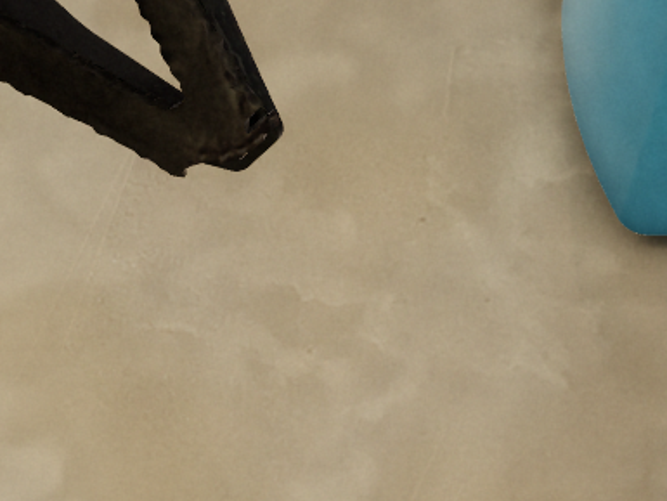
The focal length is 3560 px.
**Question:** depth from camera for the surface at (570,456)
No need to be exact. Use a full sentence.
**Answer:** Relative to the camera, the surface at (570,456) sits at a depth of 29in.

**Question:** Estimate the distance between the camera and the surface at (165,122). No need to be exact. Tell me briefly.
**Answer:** The camera is separated from the surface at (165,122) by 22in.

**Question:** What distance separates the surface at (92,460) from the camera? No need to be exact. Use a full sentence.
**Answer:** In this image, the depth of the surface at (92,460) is roughly 28in.

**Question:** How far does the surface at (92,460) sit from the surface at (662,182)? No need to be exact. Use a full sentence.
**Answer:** In the real scene, the surface at (662,182) and the surface at (92,460) are separated by 5in, point to point.

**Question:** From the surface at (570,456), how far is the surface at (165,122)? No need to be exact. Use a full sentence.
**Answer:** The distance separating the surface at (570,456) and the surface at (165,122) is roughly 8in.

